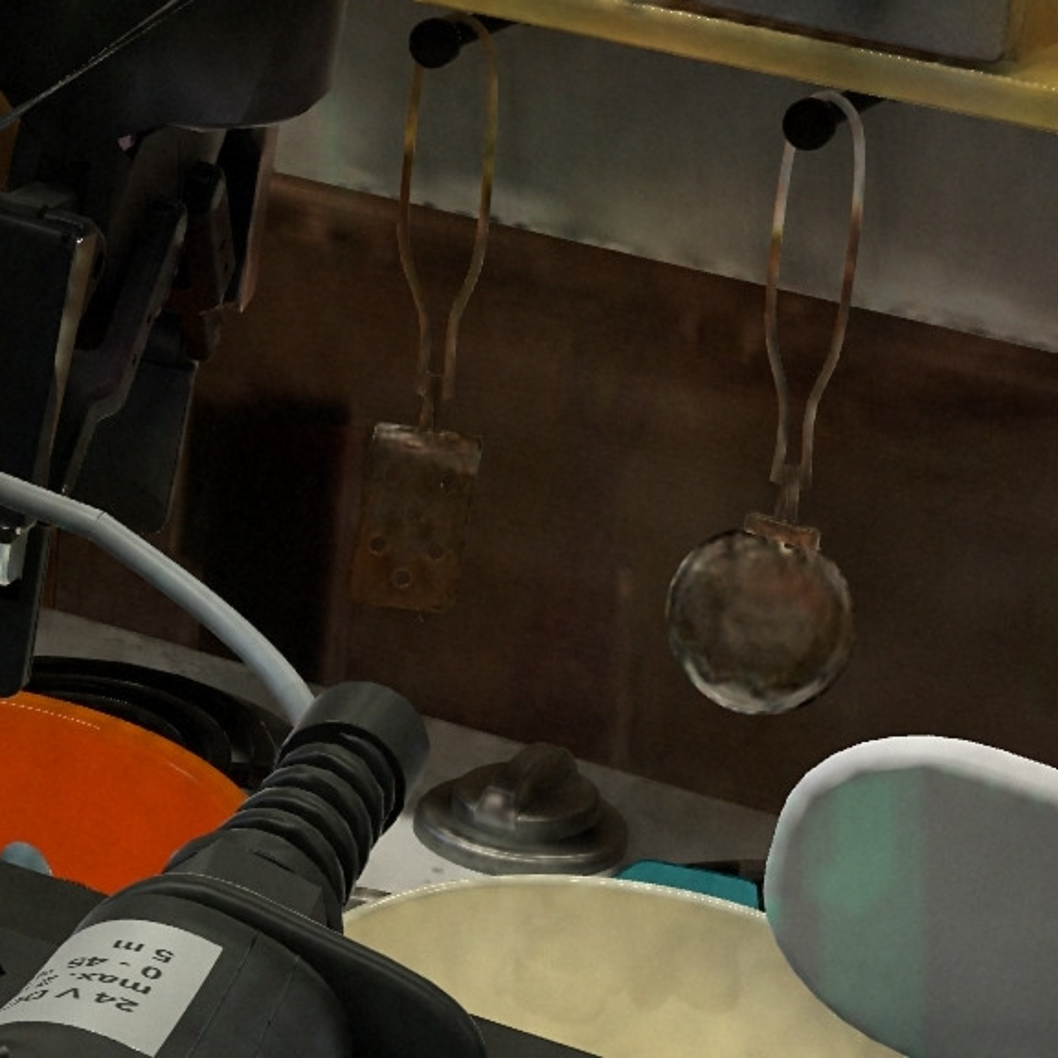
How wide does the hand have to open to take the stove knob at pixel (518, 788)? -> Approx. 0.022 metres.
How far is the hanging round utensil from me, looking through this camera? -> Approx. 1.108 metres.
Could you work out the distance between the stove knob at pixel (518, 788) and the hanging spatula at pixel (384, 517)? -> Approx. 0.075 metres.
